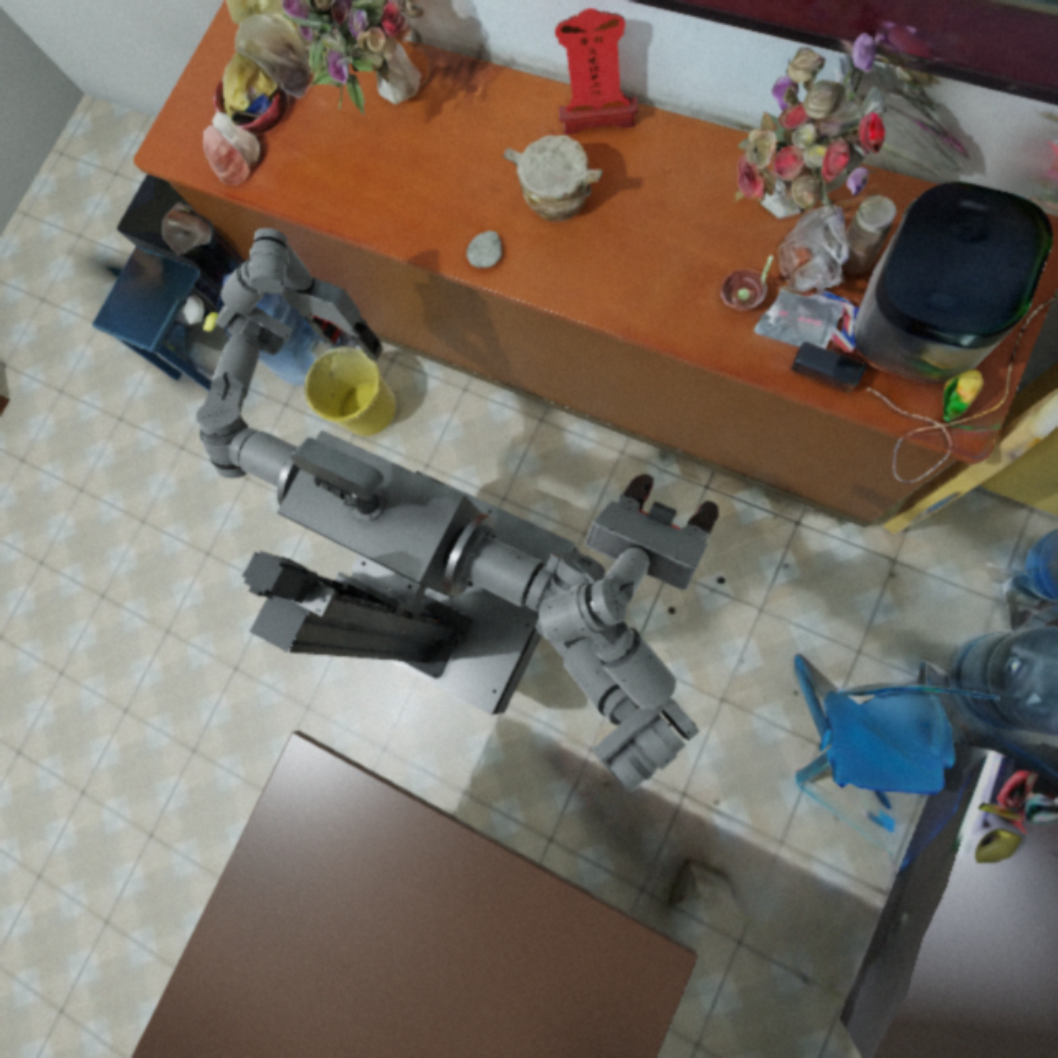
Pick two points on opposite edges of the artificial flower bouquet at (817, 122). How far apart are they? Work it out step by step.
Actual size ~ 22.4 cm
Endpoints: (762, 119), (884, 127)
Apparent size = sqrt((884 - 762)**2 + (127 - 119)**2) = 122 px
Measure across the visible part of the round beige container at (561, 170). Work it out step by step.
Actual size ~ 16.1 cm
Endpoints: (522, 191), (586, 158)
Apparent size = sqrt((586 - 522)**2 + (191 - 158)**2) = 72 px
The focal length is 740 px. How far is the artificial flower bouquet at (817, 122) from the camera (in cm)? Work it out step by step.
Distance from the camera = focal length * actual size / apparent size = 740 * 22.4 / 122 = 135.9 cm
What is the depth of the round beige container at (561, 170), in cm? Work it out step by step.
Distance from the camera = focal length * actual size / apparent size = 740 * 16.1 / 72 = 165.5 cm
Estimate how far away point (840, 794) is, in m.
2.154
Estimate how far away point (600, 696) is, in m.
1.212
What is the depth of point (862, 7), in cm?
128.4
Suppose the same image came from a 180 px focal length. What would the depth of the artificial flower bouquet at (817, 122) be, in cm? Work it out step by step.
Distance from the camera = focal length * actual size / apparent size = 180 * 22.4 / 122 = 33.0 cm
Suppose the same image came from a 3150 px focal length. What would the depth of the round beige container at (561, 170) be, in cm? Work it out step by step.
Distance from the camera = focal length * actual size / apparent size = 3150 * 16.1 / 72 = 704.4 cm
